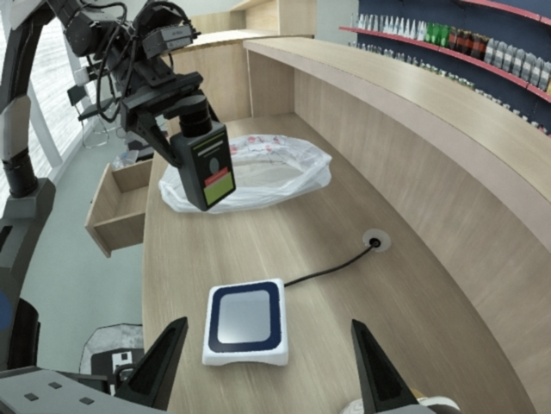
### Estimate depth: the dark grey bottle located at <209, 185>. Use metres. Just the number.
0.288

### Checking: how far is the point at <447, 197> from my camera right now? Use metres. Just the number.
0.327

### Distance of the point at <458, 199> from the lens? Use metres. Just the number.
0.305

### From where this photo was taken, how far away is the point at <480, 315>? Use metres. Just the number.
0.276

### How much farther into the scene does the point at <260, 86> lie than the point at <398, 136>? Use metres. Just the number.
0.348

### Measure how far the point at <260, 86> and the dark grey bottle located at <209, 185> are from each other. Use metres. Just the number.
0.594

